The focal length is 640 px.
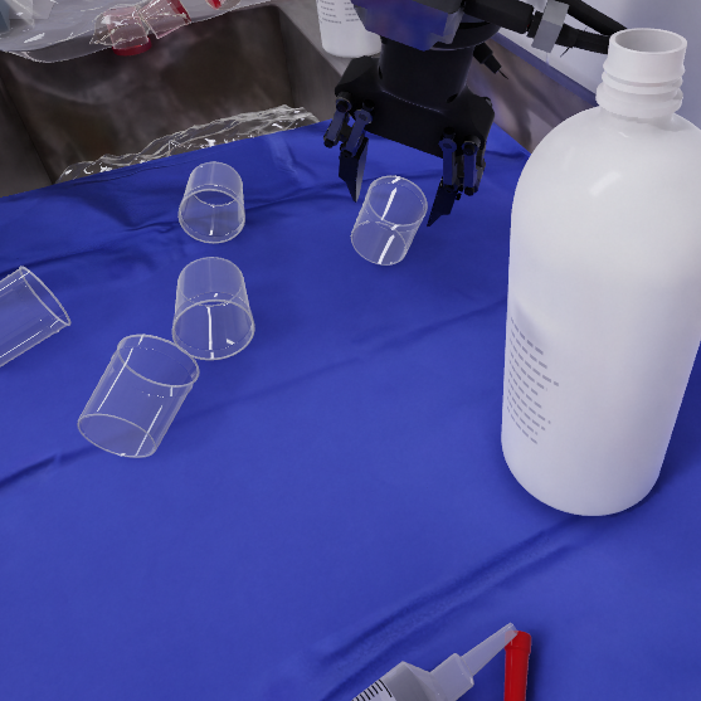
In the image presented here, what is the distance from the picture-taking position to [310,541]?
0.35 m

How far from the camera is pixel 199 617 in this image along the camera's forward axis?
330mm

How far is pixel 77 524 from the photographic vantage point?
37.2 cm

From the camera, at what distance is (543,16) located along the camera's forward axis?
213 mm

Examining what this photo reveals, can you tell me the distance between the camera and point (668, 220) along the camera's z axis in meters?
0.20

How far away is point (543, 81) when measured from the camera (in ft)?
1.65

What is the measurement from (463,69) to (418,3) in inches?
4.29

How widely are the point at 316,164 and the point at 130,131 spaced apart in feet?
1.76

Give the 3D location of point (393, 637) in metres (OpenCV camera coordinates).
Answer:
(0.022, 0.125, 0.307)

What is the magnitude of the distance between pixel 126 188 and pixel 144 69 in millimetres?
449

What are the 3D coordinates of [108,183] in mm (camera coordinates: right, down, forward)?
(-219, -159, 607)

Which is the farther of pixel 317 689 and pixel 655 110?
pixel 317 689

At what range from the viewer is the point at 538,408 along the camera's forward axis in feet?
0.94

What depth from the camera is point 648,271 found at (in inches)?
8.28

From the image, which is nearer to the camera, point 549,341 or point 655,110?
point 655,110

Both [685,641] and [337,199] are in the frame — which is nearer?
[685,641]

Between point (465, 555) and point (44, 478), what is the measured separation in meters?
0.24
